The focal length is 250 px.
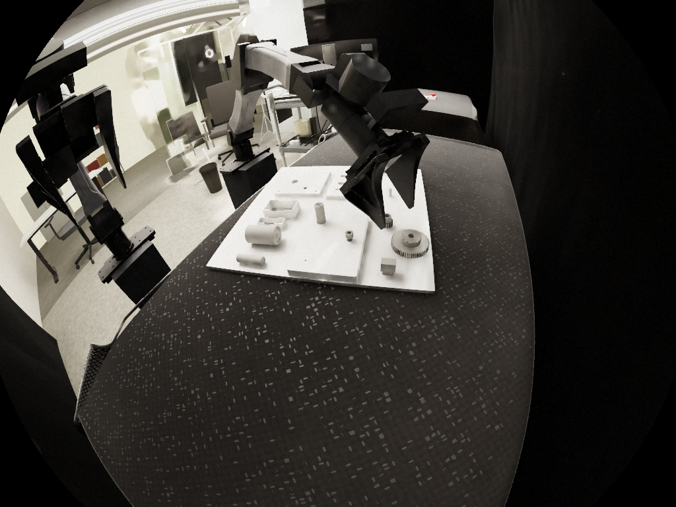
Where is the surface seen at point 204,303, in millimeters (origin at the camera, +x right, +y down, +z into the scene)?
(-213, 80, 351)

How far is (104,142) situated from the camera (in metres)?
0.173

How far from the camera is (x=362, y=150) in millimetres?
321

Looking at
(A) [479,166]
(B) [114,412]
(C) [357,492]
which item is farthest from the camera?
(A) [479,166]

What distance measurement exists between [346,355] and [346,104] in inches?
13.22

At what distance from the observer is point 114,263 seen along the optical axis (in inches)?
17.44

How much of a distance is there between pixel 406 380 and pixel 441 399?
0.154 feet

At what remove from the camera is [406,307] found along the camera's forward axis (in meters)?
0.319

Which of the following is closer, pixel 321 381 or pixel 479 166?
pixel 321 381

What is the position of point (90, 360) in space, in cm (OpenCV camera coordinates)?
(-43.7, 19.0, 24.8)

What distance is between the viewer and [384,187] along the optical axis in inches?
20.83

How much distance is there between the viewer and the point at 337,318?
1.044ft

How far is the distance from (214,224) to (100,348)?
1.833m

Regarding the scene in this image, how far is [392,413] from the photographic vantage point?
0.222 m

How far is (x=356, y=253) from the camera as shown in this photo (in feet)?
1.217

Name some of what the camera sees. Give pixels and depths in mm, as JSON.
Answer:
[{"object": "large grey gear", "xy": [403, 243], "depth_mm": 378}, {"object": "large grey cylinder", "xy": [265, 237], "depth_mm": 404}]

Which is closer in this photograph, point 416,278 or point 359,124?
point 359,124

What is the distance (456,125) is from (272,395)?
159.1 centimetres
